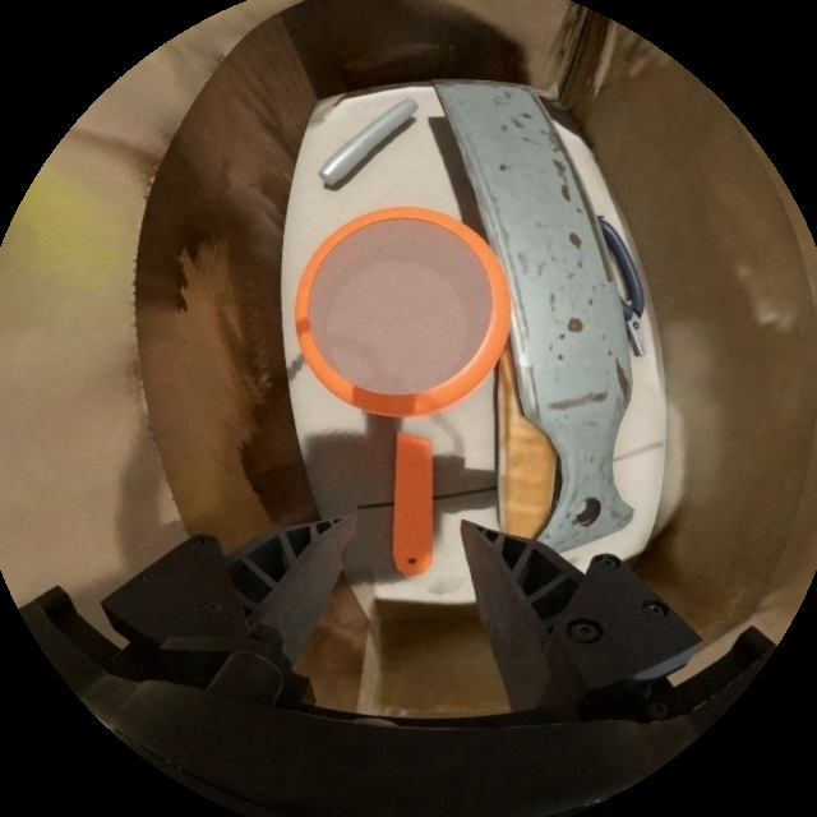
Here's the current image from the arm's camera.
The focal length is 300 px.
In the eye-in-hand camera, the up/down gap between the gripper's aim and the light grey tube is 0.24 m up.
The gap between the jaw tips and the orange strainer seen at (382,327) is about 0.09 m.
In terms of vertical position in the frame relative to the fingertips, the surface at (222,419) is further up.
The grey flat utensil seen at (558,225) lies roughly 0.20 m from the fingertips.
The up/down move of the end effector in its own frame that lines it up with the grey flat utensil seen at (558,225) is 0.16 m up.
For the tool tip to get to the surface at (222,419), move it 0.10 m left, 0.04 m up and 0.02 m forward.
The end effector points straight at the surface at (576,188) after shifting 0.12 m right and 0.20 m up.
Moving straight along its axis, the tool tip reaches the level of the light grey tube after 0.08 m.
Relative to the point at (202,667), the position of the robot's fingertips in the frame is higher.
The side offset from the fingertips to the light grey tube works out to 0.05 m left.
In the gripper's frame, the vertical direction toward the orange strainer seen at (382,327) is up.
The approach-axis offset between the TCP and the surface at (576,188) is 0.06 m.
